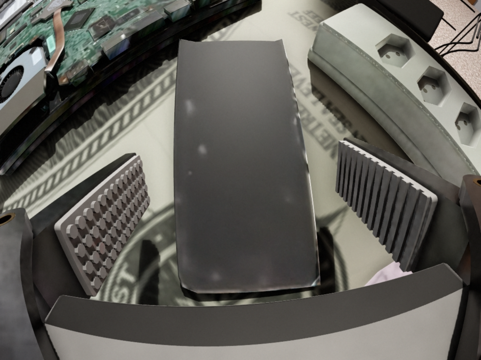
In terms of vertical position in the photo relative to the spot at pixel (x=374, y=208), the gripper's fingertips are further up.
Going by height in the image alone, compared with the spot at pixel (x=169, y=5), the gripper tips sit lower.
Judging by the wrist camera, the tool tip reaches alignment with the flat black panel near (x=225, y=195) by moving down.
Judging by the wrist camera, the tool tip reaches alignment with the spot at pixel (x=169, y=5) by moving up.
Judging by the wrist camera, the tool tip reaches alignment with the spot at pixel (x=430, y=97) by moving up.
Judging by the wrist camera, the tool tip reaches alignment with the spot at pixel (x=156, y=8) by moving up.
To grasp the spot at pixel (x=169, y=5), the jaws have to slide left.
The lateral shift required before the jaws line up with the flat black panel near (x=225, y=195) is 7 mm left.
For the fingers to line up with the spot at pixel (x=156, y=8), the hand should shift 55 mm left.
